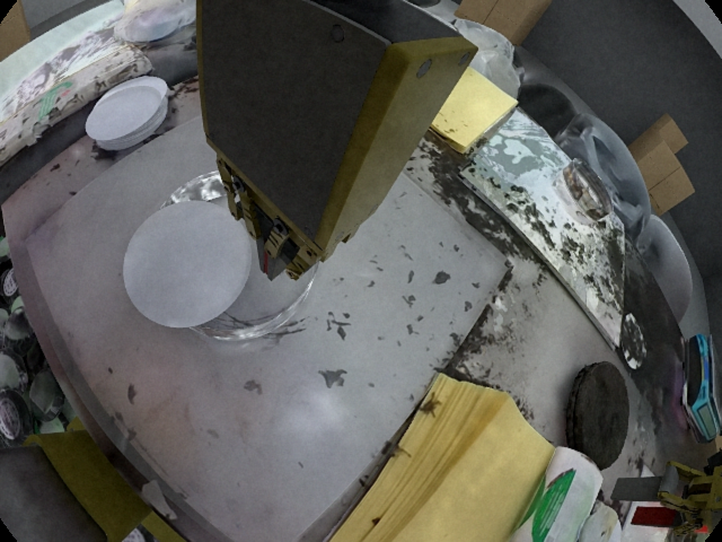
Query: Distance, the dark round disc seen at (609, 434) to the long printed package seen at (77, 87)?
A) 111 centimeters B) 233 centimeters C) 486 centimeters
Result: A
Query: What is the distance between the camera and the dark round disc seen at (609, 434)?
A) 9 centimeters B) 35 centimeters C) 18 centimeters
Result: B
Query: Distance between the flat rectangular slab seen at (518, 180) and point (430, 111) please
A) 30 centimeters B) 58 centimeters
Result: B
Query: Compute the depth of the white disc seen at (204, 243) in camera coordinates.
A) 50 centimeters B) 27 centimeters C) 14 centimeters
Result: B
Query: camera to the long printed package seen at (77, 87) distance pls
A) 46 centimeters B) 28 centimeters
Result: B
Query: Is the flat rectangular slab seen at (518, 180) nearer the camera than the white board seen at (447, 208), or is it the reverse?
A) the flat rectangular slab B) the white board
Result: B
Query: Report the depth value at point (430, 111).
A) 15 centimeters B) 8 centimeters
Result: B
